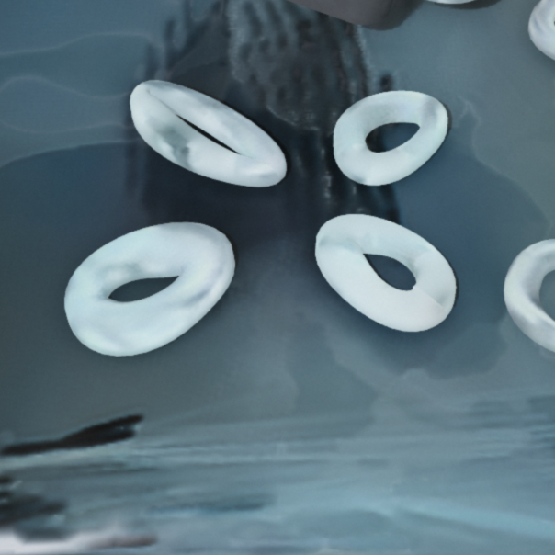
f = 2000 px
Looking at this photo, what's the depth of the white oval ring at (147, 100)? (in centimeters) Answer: 54.9 centimetres.
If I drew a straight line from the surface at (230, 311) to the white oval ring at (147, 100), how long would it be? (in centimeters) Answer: 7.3 centimetres.
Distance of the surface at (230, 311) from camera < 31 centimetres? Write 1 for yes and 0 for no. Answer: 0
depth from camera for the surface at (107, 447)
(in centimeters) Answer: 49.4 centimetres.
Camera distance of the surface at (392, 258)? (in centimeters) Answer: 51.6 centimetres.
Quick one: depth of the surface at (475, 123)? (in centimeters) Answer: 54.6 centimetres.
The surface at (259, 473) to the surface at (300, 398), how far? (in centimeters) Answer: 2.2 centimetres.
